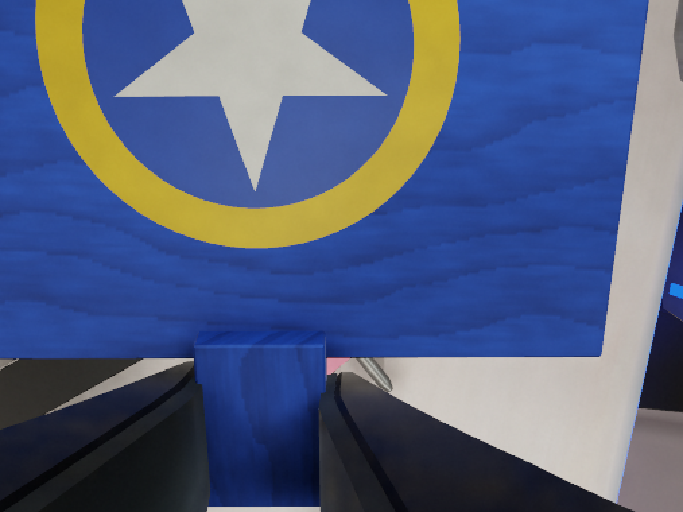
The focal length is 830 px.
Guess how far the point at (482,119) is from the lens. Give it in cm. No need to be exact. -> Depth: 9 centimetres.
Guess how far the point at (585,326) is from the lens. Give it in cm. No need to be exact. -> About 10 centimetres from the camera.
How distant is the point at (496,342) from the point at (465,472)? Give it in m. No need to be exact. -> About 0.04 metres apart.
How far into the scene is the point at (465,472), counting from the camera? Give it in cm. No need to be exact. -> Somewhere near 7 centimetres.
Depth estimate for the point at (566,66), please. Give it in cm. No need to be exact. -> Roughly 9 centimetres.
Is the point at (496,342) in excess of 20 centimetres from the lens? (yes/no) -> No.
